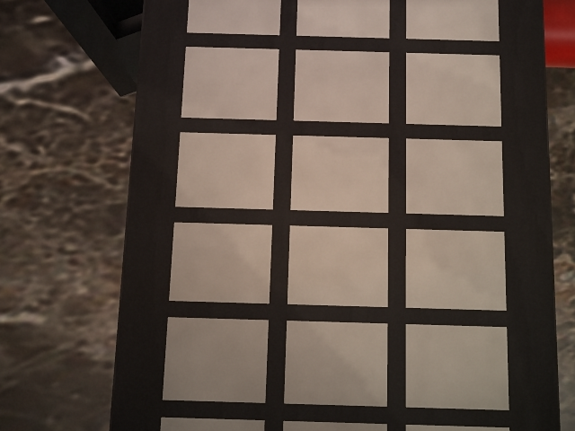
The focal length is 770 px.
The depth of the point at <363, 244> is 8.6 cm.
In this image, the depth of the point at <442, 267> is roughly 8.5 cm.
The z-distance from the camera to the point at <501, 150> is 8.8 cm.
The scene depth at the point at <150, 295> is 8.5 cm.
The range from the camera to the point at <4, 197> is 23.7 cm.
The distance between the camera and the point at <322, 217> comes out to 8.6 cm.
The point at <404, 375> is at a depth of 8.2 cm.
